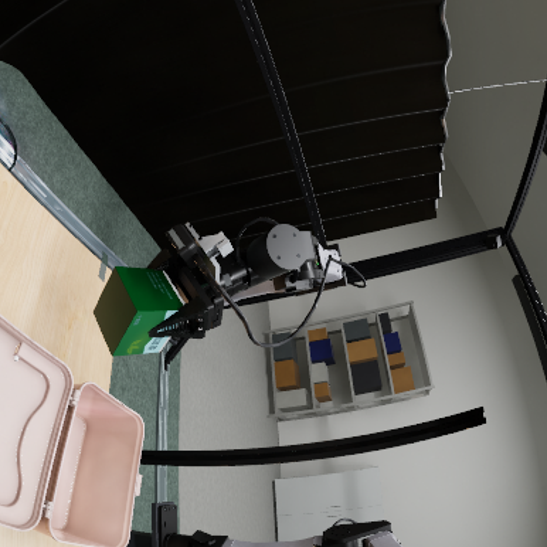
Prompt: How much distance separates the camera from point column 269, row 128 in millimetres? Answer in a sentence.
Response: Point column 269, row 128 appears at a camera distance of 1488mm.

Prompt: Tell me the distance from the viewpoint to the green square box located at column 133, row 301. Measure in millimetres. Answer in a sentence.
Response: Seen from the camera, the green square box located at column 133, row 301 lies at a depth of 370mm.

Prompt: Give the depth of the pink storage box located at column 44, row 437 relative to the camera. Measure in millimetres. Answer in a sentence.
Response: The distance between the lens and the pink storage box located at column 44, row 437 is 325mm.

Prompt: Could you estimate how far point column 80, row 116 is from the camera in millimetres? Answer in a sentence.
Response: Relative to the camera, point column 80, row 116 sits at a depth of 1356mm.

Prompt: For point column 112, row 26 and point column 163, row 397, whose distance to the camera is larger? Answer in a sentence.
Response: From the camera's viewpoint, the farther of point column 112, row 26 and point column 163, row 397 is point column 163, row 397.

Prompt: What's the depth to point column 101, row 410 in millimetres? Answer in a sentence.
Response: The camera depth at point column 101, row 410 is 479mm.

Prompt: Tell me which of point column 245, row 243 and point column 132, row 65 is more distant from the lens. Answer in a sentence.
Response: Between point column 245, row 243 and point column 132, row 65, the object deeper in the scene is point column 245, row 243.

